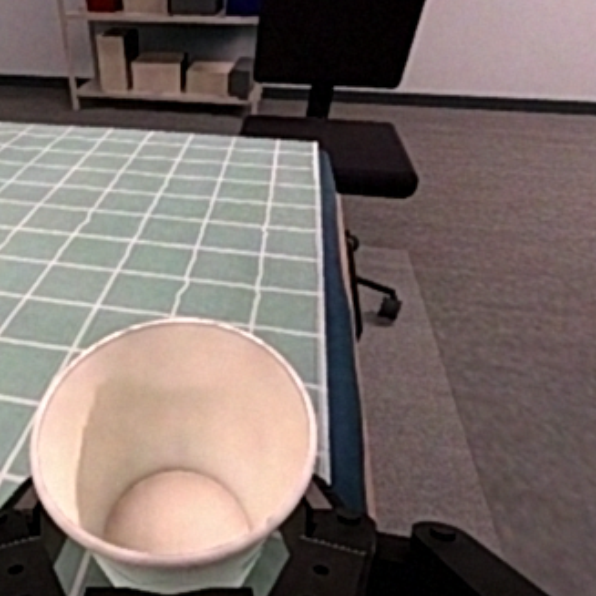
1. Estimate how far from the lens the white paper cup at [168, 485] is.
It's roughly 0.164m from the lens.
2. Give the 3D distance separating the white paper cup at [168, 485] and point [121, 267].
Just about 0.167m.
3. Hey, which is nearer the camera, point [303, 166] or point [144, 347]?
Looks like point [144, 347].
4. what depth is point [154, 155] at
Depth: 0.428m.
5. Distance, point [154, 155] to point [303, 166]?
Somewhere around 0.149m.
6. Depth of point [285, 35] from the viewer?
Approximately 1.333m.
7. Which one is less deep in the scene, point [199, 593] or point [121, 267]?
Point [199, 593] is nearer the lens.
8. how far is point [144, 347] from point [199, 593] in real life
I'd say 0.076m.
